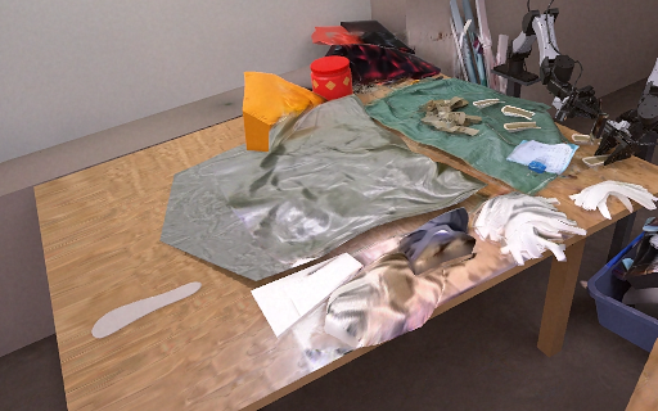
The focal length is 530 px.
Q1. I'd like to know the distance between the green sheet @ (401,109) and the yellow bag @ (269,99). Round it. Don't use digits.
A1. Two feet.

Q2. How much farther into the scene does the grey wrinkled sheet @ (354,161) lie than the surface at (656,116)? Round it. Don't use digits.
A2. One foot.

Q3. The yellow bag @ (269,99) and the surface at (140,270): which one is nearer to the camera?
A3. The surface at (140,270).

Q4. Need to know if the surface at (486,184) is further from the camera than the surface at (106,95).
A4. No.

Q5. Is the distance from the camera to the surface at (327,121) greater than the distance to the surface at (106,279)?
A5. Yes.

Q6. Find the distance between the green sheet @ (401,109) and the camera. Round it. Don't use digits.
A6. Seven feet.

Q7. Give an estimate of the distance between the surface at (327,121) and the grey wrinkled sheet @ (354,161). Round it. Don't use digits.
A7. One foot.

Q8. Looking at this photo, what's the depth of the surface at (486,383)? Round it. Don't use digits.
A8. Six feet.

